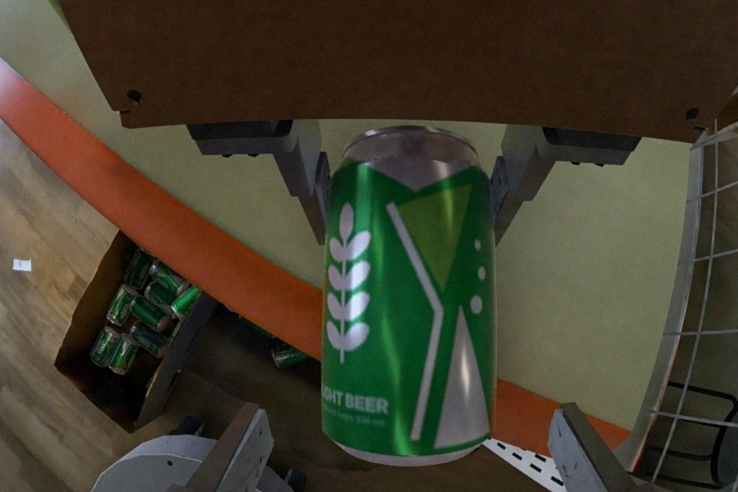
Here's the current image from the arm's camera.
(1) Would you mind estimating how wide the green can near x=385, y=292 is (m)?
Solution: Something like 0.057 m.
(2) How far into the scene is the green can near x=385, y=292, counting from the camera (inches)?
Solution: Around 4.3 in.
